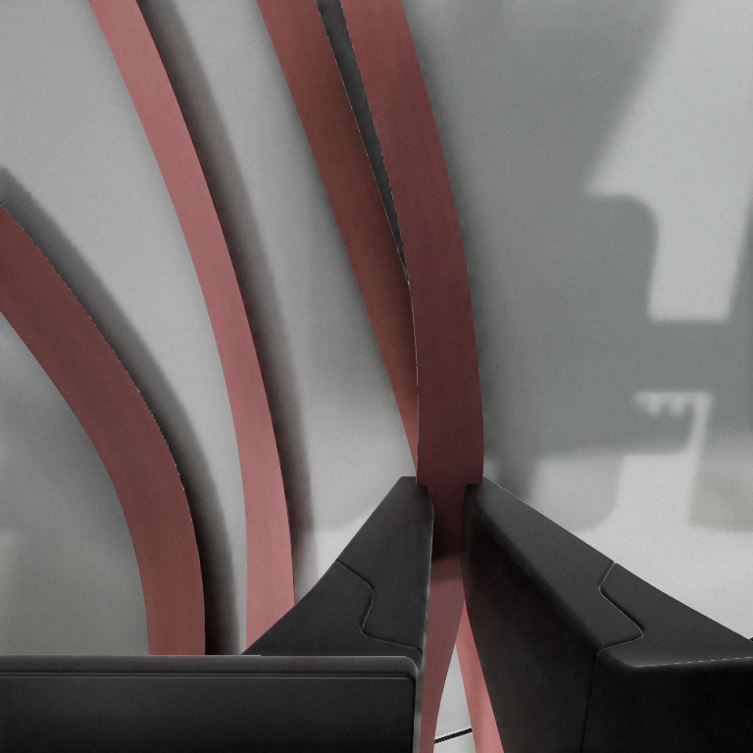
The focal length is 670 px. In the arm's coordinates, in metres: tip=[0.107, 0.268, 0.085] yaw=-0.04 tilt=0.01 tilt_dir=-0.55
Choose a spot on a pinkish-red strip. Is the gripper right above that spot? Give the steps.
Pinkish-red strip: pixel (230, 332)
Spot straight below the gripper: (428, 474)
Error right in the picture ≈ -0.034 m
Error up in the picture ≈ 0.027 m
Picture right, in the arm's axes = (cos(yaw), sin(yaw)) = (cos(-0.04), sin(-0.04)) = (0.999, -0.040)
Picture up, in the arm's axes = (-sin(yaw), cos(yaw)) = (0.040, 0.999)
Move = error right * picture right + error up * picture up = -0.034 * (0.999, -0.040) + 0.027 * (0.040, 0.999) = (-0.033, 0.028) m
Goal = tip + move = (0.107, 0.268) + (-0.033, 0.028) = (0.074, 0.296) m
Length of the move = sqrt((-0.033)^2 + 0.028^2) = 0.043 m
Lined up (within 0.02 m)? 0.043 >= 0.02, so no
